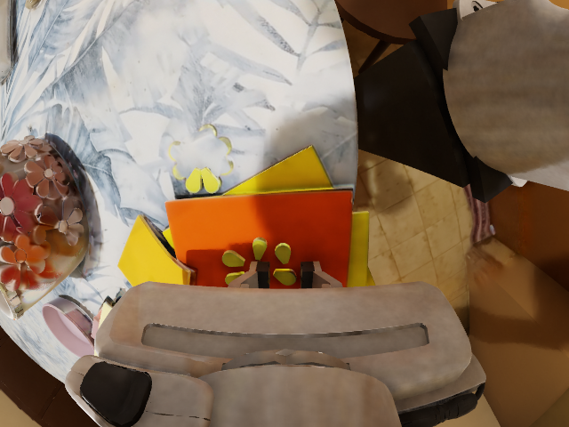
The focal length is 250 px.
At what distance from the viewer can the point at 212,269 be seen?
198 millimetres

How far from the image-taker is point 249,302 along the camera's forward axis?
0.415 ft

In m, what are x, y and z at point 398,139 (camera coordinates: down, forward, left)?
(-0.097, 0.288, -0.150)

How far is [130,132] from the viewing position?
172 millimetres

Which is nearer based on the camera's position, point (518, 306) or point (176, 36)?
point (176, 36)

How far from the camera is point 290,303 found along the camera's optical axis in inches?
4.95

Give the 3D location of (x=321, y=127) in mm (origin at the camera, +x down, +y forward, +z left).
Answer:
(-64, 173, -27)

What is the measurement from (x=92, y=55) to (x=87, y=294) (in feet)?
0.915

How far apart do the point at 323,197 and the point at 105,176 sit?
0.197 metres

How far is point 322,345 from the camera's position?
0.330 ft

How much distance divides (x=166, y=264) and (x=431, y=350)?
0.662 feet

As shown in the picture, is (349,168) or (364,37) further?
(364,37)

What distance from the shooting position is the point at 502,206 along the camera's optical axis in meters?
0.790

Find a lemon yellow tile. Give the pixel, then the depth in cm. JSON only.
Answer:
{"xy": [359, 230], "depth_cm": 19.1}

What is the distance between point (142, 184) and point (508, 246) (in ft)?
4.488

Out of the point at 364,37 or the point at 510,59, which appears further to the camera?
the point at 364,37

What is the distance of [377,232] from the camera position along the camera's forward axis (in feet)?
3.135

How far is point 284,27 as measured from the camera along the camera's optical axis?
5.76 inches
